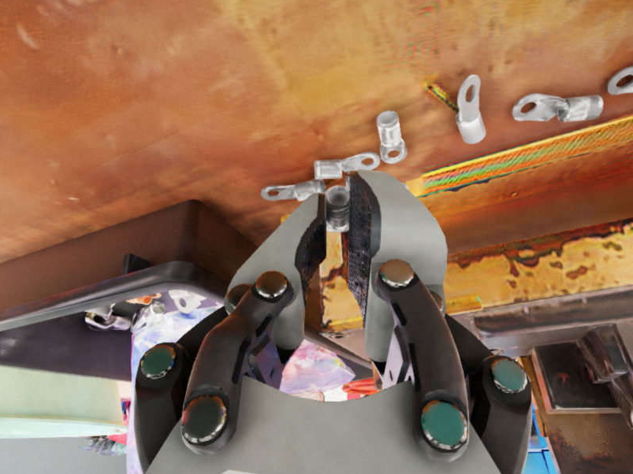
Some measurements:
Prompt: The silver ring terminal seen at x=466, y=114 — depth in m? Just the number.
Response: 0.144

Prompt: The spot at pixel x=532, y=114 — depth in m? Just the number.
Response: 0.157

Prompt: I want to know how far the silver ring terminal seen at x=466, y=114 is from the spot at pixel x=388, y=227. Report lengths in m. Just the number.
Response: 0.087

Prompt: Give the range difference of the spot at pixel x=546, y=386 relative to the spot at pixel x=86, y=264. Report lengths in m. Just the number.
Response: -0.045

